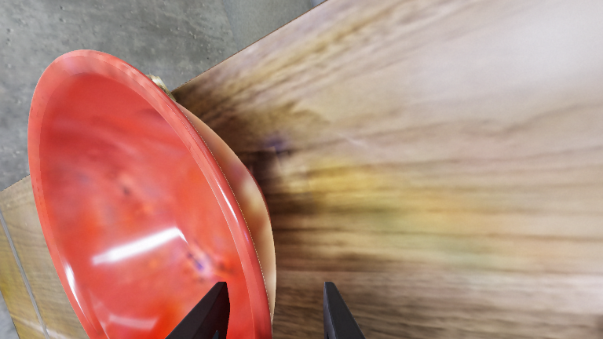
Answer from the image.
the surface at column 601, row 210 range from camera:
85mm
depth at the surface at column 542, row 38:
84mm
the surface at column 215, row 63 depth value:
1146mm
Euclidean the surface at column 215, row 63–the surface at column 385, row 233:
1162mm
Euclidean distance the surface at column 46, row 313 to the surface at column 222, row 257:
451mm
